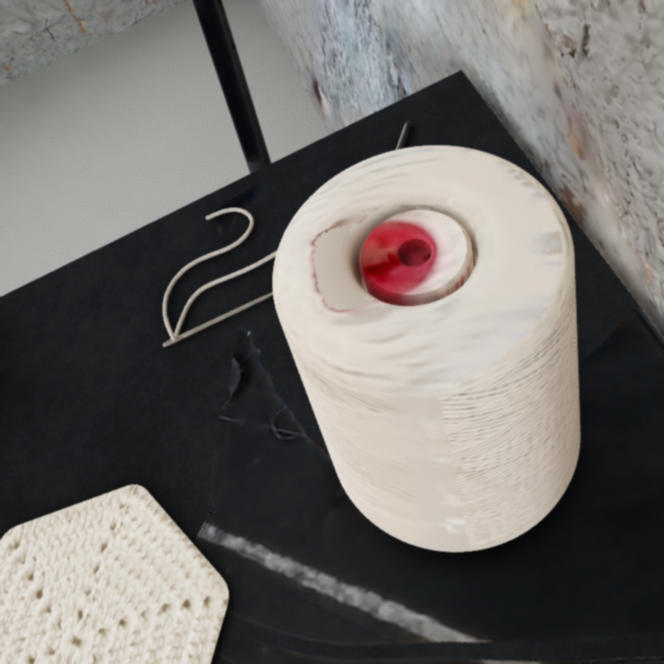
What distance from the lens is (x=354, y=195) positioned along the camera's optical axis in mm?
223

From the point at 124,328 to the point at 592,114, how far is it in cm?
31.8

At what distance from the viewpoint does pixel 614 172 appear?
344 mm

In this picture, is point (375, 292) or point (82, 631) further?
point (82, 631)

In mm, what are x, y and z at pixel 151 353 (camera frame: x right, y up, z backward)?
(-119, -14, -427)

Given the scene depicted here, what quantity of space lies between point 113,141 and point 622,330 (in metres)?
1.615

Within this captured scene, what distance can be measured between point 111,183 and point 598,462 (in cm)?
153.5

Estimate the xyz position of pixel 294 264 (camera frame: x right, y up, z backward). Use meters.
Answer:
(-0.013, 0.022, -0.215)

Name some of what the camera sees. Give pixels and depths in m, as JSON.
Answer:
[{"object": "cream cord spool", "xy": [459, 370], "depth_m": 0.184}, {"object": "black pipe", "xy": [245, 120], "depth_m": 0.643}, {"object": "metal yarn needle", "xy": [199, 328], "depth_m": 0.423}, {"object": "beige sewing cord", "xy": [171, 335], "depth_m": 0.423}]

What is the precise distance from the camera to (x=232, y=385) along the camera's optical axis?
0.401 m

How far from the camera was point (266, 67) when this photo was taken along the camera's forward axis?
1.699m

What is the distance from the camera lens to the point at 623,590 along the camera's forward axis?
299mm

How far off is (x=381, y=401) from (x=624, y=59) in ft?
0.709

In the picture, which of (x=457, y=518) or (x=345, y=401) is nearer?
(x=345, y=401)

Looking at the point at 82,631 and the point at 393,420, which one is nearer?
the point at 393,420

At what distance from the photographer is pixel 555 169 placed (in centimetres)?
42.0

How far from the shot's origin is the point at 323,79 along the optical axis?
1.223 metres

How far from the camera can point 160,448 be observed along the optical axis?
15.41 inches
